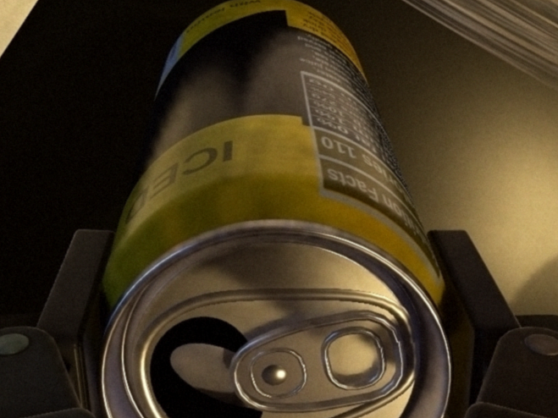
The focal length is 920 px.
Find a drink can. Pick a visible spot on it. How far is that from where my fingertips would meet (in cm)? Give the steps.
Where the fingertips would meet: at (269, 265), depth ≈ 16.9 cm
Drink can: at (256, 135), depth ≈ 15.2 cm
Forward = object depth − fingertip depth = 15.2 − 16.9 = -1.7 cm
Right of the fingertips ≈ -0.2 cm
Down from the fingertips ≈ -2.3 cm
Straight-line distance = √(forward² + right² + down²) = √((-1.7)² + (-0.2)² + (-2.3)²) = 2.9 cm
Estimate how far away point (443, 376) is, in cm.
13.6
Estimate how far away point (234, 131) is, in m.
0.155
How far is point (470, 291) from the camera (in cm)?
14.0
